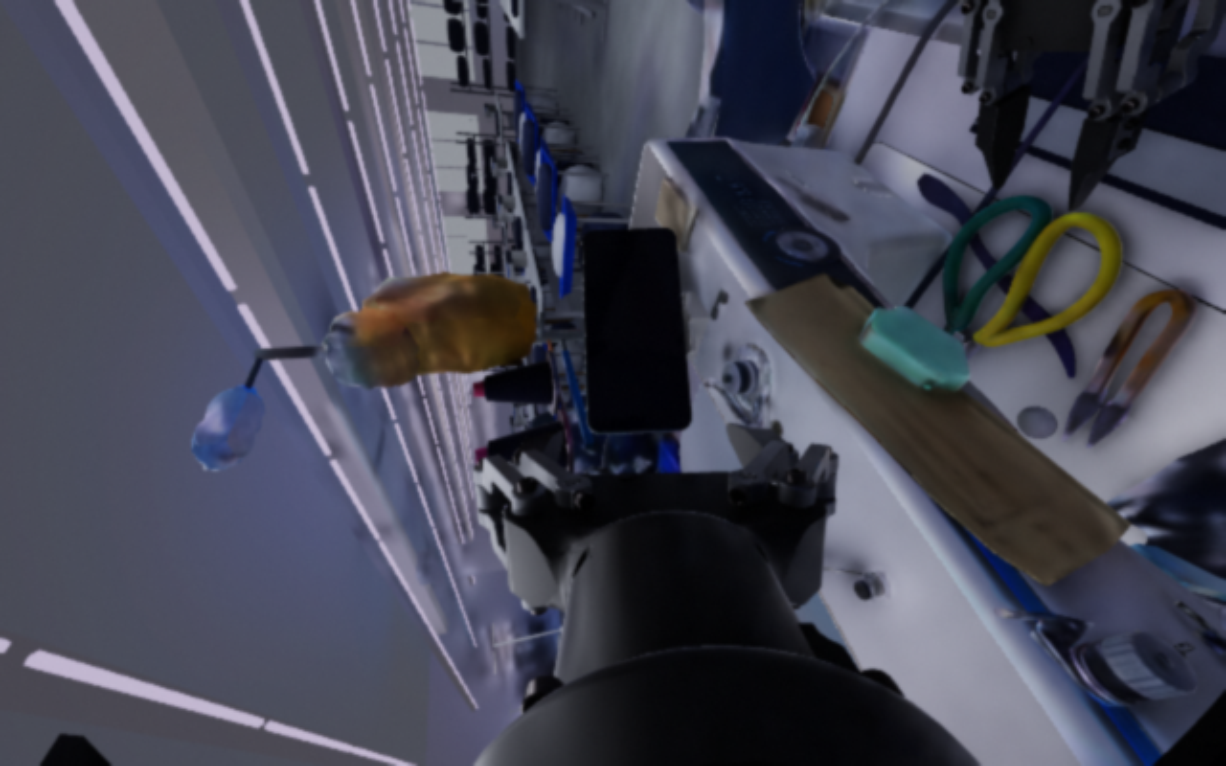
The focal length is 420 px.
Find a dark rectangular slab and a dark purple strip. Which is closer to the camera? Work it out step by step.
Dark rectangular slab: at (615, 276), depth: about 32.1 cm
Dark purple strip: at (931, 192), depth: about 36.2 cm
Comparison: 32.1 < 36.2
Closer to the camera: dark rectangular slab
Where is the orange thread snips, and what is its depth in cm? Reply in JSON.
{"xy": [1123, 336], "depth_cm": 25.4}
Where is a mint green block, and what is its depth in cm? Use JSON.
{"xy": [897, 347], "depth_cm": 20.9}
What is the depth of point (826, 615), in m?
0.571
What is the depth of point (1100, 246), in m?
0.261
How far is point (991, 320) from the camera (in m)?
0.322
